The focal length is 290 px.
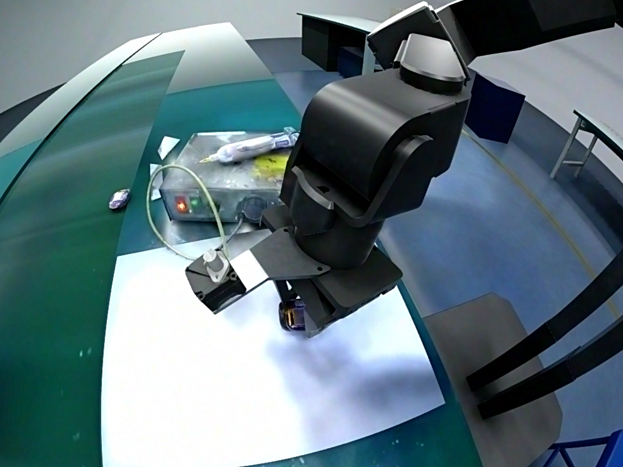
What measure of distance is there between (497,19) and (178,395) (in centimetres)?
55.8

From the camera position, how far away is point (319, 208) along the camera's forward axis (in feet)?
0.52

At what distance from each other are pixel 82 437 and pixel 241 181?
34.6 centimetres

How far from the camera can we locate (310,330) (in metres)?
0.22

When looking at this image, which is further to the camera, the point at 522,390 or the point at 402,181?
the point at 522,390

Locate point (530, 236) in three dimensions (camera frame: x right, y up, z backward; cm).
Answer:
(142.1, -0.5, -150.3)

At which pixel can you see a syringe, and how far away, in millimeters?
(244, 148), 352 millimeters

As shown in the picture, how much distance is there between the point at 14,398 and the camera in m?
0.16

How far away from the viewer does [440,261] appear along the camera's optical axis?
131.1 cm

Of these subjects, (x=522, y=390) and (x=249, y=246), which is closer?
(x=249, y=246)

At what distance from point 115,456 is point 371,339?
0.910ft

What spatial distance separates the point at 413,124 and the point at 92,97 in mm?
1257

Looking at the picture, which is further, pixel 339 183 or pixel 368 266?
pixel 368 266

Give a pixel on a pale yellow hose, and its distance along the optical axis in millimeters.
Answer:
[214,210], 297 millimeters

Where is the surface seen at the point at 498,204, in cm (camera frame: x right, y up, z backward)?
(127.6, 20.4, -168.6)

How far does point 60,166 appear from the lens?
0.48 metres

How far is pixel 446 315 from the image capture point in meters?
0.84

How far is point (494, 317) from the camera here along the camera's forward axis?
2.759 feet

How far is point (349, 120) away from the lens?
0.450ft
